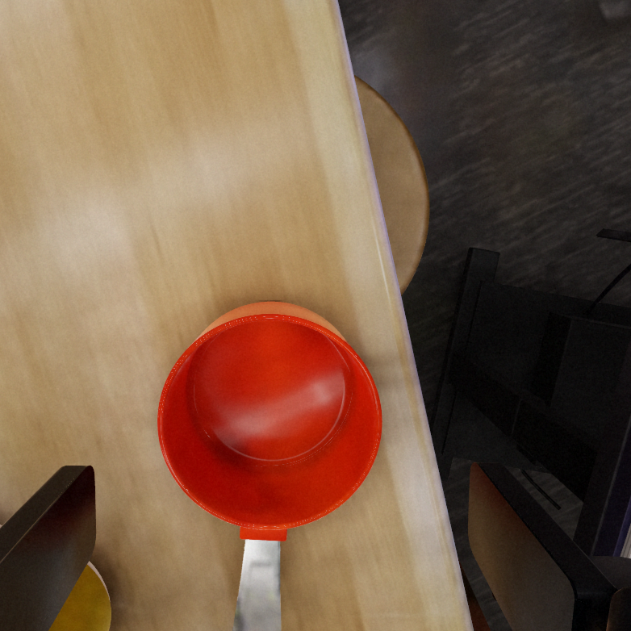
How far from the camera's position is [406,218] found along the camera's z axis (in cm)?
49.0

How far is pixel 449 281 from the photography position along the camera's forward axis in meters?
1.186

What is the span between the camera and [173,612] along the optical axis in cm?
19.4

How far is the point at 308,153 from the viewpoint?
0.532ft

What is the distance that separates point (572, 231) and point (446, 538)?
1.215 metres

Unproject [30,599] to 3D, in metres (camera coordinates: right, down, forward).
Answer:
(-0.049, 0.049, 0.077)

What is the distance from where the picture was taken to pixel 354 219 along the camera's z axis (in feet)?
0.553

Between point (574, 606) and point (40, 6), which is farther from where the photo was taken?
point (40, 6)

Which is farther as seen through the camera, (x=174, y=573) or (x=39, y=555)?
(x=174, y=573)

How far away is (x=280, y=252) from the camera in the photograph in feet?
0.553

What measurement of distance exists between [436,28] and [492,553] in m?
1.269

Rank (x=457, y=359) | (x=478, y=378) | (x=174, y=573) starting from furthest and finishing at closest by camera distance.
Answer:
(x=457, y=359) > (x=478, y=378) > (x=174, y=573)

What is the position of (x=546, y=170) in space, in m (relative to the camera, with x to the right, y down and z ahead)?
(0.600, -0.382, 1.157)

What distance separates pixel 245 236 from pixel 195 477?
0.289 feet

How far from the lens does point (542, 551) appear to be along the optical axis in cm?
7.7

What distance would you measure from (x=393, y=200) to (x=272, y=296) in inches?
13.86

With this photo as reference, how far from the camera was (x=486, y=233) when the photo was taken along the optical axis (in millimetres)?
1172
